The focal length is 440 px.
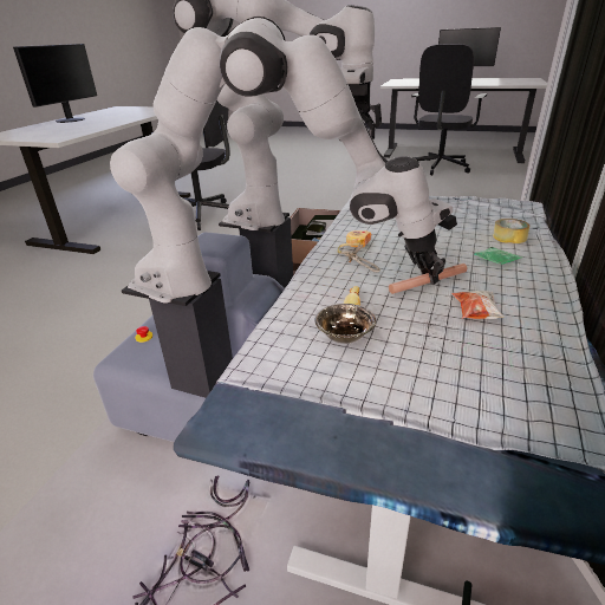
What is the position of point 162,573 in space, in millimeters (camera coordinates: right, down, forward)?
(-375, 726, 1171)

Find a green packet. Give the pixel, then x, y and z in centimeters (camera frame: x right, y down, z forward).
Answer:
(501, 255), at (56.7, -13.3, 124.5)

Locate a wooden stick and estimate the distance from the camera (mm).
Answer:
(404, 283), 1111 mm

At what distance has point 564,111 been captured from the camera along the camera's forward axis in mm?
1456

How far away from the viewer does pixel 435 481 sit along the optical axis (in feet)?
2.129

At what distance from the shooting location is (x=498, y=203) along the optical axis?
1.653m

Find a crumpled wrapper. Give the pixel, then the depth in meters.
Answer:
(482,305), 0.995 meters

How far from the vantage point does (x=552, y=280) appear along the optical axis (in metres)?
1.142

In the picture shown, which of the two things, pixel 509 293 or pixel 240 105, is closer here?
pixel 509 293

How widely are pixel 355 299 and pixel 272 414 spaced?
0.384 meters

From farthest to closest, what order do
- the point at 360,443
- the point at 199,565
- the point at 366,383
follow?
the point at 199,565 → the point at 366,383 → the point at 360,443

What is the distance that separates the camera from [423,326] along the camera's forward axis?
98.8 cm

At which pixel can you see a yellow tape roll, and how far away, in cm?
[518, 232], 132.3 cm

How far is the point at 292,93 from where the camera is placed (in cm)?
85.1

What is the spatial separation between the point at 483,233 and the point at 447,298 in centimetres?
45.9

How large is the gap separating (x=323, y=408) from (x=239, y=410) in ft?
0.493

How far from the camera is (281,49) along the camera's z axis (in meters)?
0.793

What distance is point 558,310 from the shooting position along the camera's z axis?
102.4cm

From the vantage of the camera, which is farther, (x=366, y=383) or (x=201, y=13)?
(x=201, y=13)

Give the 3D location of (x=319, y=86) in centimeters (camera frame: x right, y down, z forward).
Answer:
(3.2, -40.5, 82.0)

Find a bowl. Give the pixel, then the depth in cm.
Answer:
[351,324], 99.6 cm

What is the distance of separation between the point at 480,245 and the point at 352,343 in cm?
65.3
